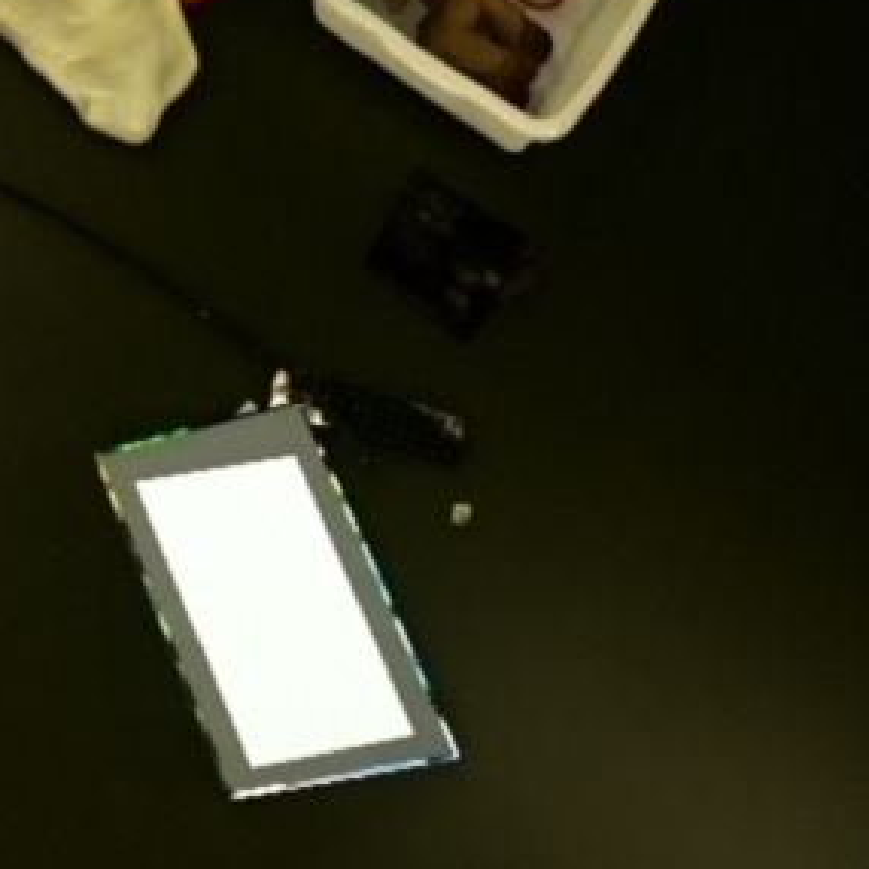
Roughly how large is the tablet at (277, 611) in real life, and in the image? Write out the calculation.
Actual span ≈ 30.0 cm
Edge pixels: (204, 426), (343, 777)
Span in the image = √((343 - 204)² + (777 - 426)²) = 378 px
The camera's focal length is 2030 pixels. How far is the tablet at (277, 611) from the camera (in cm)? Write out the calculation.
Distance = focal length × actual span / span in the image = 2030 × 30.0 / 378 = 161.1 cm
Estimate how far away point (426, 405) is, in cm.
174.8
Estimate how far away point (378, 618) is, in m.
1.651
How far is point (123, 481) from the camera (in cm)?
159.6
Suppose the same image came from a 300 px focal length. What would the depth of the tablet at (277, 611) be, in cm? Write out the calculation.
Distance = focal length × actual span / span in the image = 300 × 30.0 / 378 = 23.8 cm
